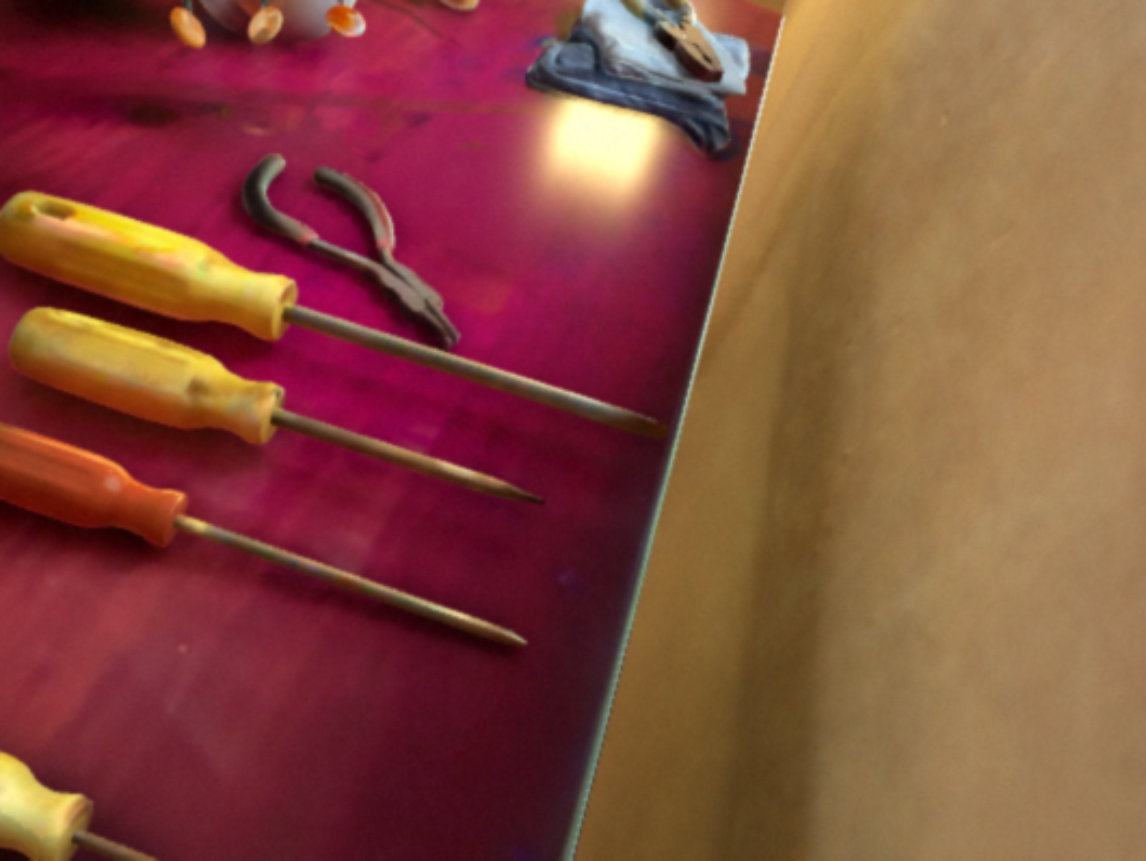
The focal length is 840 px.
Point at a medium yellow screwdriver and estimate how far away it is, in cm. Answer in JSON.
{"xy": [141, 388], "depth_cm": 27.8}
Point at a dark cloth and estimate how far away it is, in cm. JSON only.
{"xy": [578, 59], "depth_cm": 51.5}
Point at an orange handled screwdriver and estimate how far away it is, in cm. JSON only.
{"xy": [46, 487], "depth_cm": 24.9}
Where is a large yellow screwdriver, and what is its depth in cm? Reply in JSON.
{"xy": [137, 262], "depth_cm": 31.1}
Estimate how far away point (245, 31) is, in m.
0.484
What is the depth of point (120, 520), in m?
0.255
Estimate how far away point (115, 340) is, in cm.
28.3
